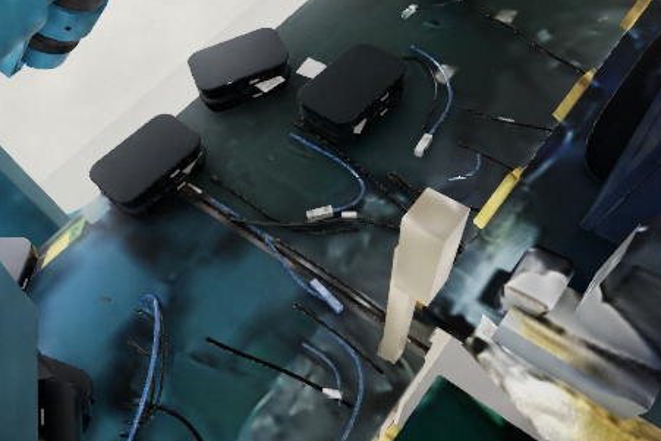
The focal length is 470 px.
> How much does the black box at column 367, row 63 measure along its longest side? Answer in a sentence.
The span of the black box at column 367, row 63 along its longest direction is 163 millimeters.
